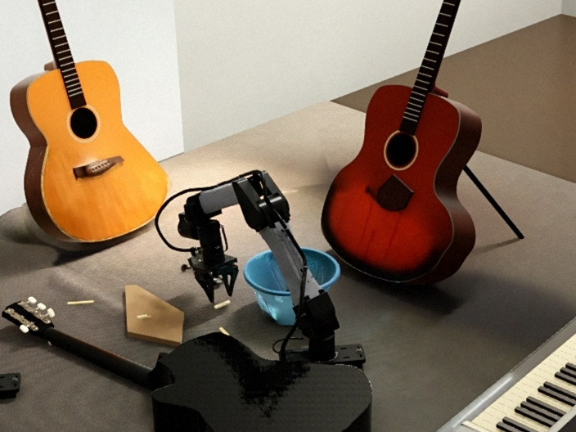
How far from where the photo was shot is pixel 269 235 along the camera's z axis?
9.344 feet

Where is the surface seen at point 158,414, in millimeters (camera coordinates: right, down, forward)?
(-277, 424, 2633)

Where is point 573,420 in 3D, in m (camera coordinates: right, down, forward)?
(0.585, 0.419, 2.530)

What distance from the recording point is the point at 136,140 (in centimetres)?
350.6

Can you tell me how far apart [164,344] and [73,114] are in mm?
756

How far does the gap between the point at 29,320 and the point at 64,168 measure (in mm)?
500

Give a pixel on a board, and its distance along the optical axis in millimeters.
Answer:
[170, 326], 3041 millimeters

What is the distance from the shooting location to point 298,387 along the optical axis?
2654 millimetres

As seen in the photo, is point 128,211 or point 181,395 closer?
point 181,395

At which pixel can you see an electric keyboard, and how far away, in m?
(540, 409), 2.575 m

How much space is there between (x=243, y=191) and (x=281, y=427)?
0.59 m

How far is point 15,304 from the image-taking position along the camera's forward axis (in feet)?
10.09

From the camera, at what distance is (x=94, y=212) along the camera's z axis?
3.41 meters

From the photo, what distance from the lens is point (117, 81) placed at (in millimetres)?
3466

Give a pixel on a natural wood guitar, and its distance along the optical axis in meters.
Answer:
(69, 150), 3.362 meters

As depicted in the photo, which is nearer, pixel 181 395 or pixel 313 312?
pixel 181 395

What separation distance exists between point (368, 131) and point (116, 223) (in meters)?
0.76

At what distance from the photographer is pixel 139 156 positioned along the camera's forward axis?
351.2 cm

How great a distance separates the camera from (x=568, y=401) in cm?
260.0

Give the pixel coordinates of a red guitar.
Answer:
(392, 234)

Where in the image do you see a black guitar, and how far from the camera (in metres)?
(321,427), 2.526 metres

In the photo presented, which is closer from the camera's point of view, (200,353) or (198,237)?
(200,353)
